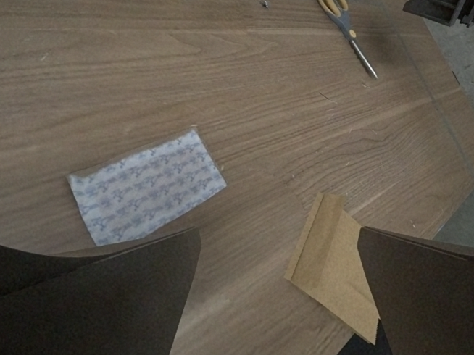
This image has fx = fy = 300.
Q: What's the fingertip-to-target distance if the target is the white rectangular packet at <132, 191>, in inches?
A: 7.0 in
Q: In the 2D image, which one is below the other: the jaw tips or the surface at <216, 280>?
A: the surface at <216, 280>
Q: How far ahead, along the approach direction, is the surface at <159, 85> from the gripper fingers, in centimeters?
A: 20.5 cm
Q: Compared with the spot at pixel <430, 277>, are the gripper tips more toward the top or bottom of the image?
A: top
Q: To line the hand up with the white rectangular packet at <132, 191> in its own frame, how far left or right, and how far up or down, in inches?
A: left 4.7 in / down 2.8 in
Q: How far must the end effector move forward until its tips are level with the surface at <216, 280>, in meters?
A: 0.080 m
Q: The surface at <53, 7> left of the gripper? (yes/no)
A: yes
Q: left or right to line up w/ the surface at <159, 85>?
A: left
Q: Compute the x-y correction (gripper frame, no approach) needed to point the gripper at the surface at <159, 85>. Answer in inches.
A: left 4.7 in / down 0.6 in
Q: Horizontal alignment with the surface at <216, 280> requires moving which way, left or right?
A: left
